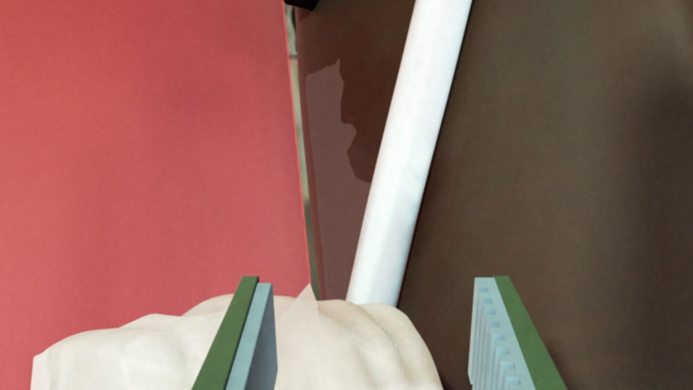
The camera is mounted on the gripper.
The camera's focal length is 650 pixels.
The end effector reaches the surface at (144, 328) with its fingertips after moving 0.134 m left, 0.144 m down and 0.211 m forward.
